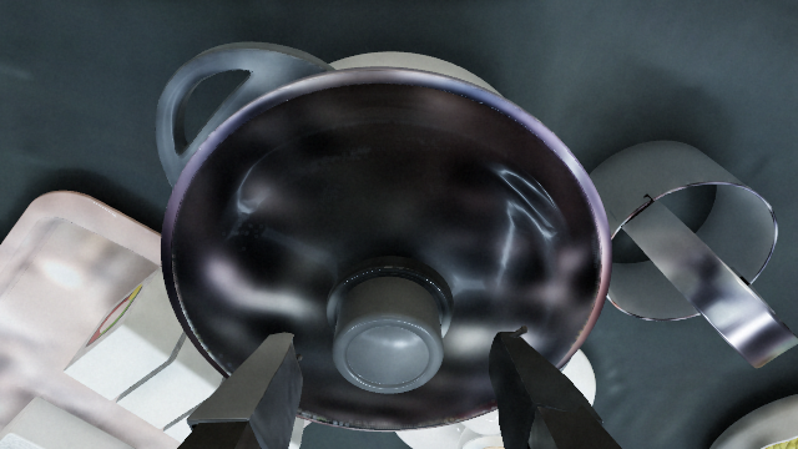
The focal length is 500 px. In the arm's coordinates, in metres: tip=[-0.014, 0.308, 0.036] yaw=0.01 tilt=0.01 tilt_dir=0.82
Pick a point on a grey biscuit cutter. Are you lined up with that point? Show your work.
Grey biscuit cutter: at (695, 261)
Spot straight below the gripper: (395, 328)
Error right in the picture ~ 0.081 m
Error up in the picture ~ 0.012 m
Picture right, in the arm's axes = (cos(yaw), sin(yaw)) = (cos(0.01), sin(0.01)) = (1.000, 0.010)
Picture up, in the arm's axes = (-sin(yaw), cos(yaw)) = (-0.010, 1.000)
Move = error right * picture right + error up * picture up = 0.081 * (1.000, 0.010) + 0.012 * (-0.010, 1.000) = (0.081, 0.013) m
New position = tip + move = (-0.014, 0.308) + (0.081, 0.013) = (0.067, 0.321) m
Distance to move = sqrt(0.081**2 + 0.013**2) = 0.082 m
Lined up (within 0.02 m)? 0.082 >= 0.02, so no
